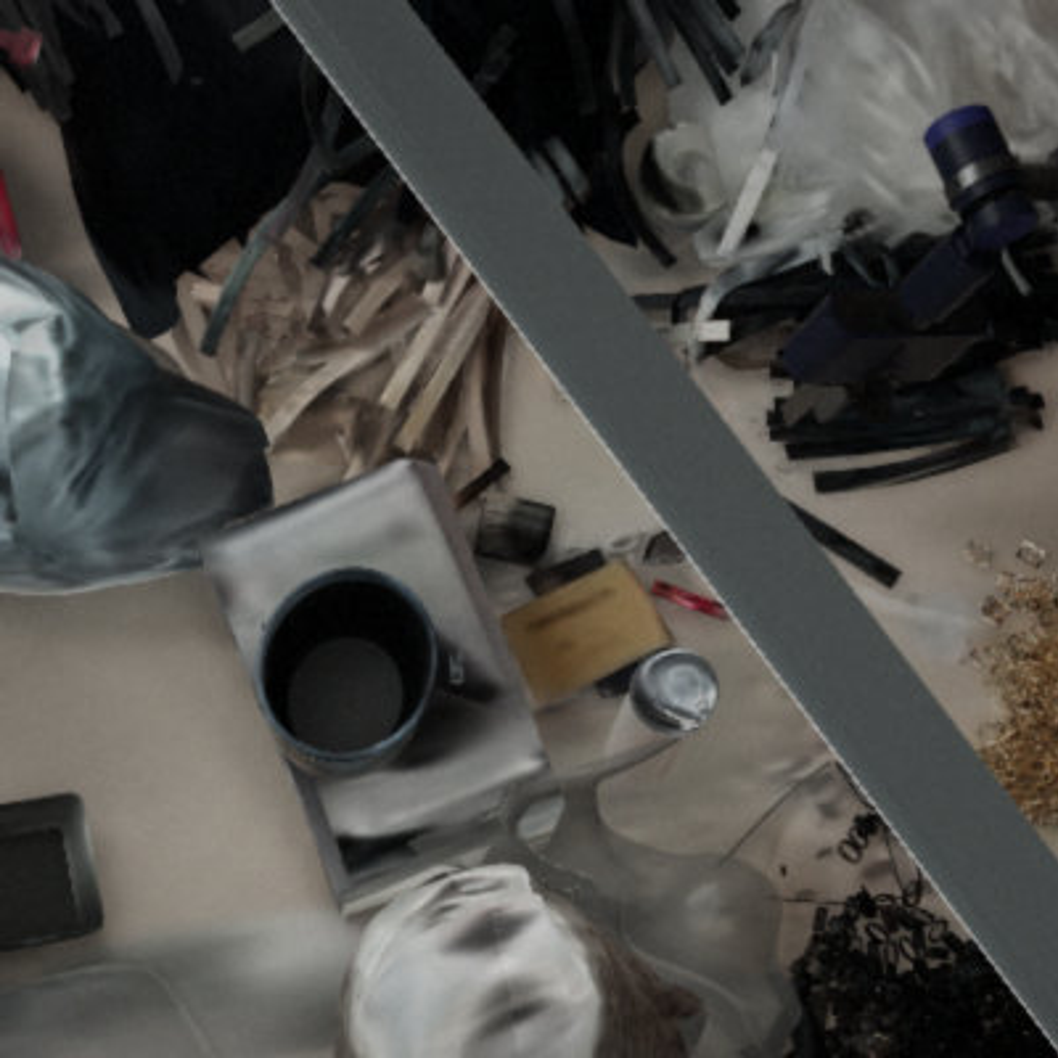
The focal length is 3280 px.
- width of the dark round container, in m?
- Roughly 0.14 meters
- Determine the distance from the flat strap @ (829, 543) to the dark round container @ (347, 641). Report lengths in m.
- Roughly 0.48 meters
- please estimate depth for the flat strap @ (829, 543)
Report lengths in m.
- Roughly 2.97 meters
